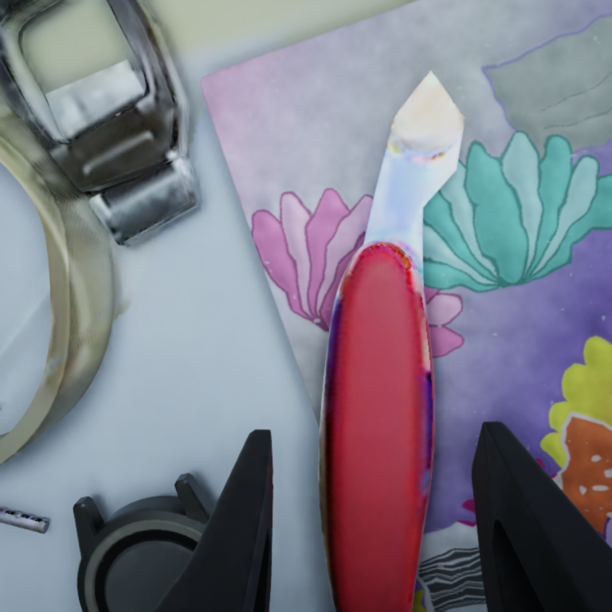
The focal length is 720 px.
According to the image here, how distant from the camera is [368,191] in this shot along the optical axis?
0.14 m

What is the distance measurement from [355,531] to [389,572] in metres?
0.01

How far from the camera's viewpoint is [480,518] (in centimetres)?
11.8

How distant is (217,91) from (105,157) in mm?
26

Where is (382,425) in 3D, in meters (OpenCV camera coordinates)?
(0.014, 0.022, 0.135)

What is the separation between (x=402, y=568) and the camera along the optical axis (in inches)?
5.52

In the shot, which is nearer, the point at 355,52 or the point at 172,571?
the point at 355,52

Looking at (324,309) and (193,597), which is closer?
(193,597)

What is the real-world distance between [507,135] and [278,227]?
46 millimetres

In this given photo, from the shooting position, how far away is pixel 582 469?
0.14 m

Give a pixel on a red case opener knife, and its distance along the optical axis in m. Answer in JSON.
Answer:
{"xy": [366, 339], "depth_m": 0.132}

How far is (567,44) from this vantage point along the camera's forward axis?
5.08 inches

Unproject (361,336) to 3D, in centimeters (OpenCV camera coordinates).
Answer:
(1.0, 0.6, 13.2)

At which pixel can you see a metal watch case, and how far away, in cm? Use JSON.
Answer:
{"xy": [116, 111], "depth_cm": 14.7}

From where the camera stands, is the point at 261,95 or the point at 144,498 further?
the point at 144,498

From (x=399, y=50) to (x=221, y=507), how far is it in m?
0.09

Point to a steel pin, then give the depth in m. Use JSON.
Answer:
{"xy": [4, 515], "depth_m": 0.168}

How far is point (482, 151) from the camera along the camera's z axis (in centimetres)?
13.4

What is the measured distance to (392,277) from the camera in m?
0.13

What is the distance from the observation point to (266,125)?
138 mm
